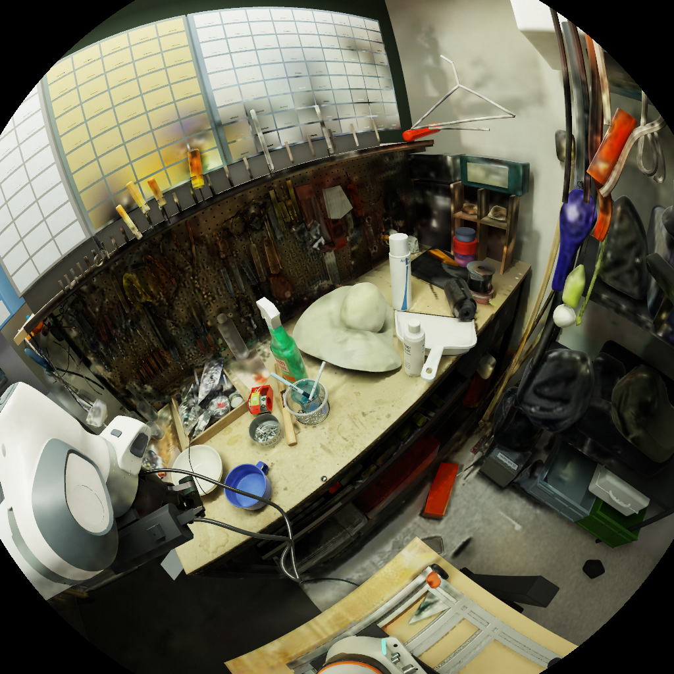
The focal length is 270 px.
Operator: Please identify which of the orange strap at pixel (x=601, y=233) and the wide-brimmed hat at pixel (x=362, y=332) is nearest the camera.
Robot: The orange strap.
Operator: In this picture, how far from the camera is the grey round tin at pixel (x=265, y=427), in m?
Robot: 0.654 m.
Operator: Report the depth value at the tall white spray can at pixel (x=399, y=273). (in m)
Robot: 0.803 m.
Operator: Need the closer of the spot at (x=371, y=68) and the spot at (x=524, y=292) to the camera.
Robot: The spot at (x=371, y=68).
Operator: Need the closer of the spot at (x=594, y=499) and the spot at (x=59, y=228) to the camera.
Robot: The spot at (x=59, y=228).
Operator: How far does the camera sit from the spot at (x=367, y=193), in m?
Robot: 0.948 m.
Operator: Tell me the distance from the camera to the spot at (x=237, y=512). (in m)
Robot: 0.493 m.
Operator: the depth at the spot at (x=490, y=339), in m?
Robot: 0.957 m.
